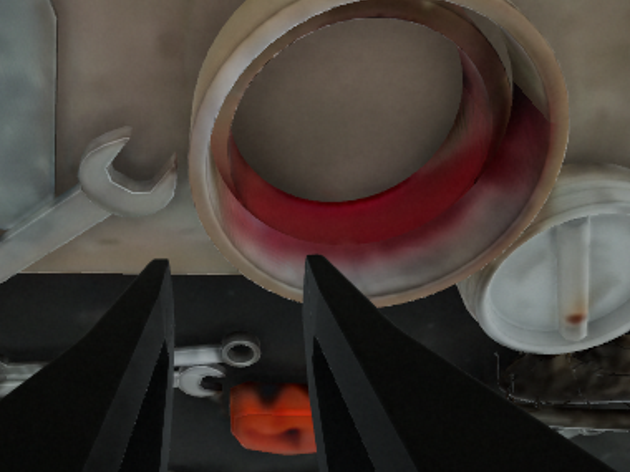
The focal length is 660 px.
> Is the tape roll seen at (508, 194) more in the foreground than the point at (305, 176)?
yes
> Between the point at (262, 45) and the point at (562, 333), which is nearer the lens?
the point at (262, 45)
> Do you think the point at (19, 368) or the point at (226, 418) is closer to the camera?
the point at (19, 368)
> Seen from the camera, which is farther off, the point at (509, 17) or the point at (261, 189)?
the point at (261, 189)
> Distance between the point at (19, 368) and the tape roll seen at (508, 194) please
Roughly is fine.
20 cm
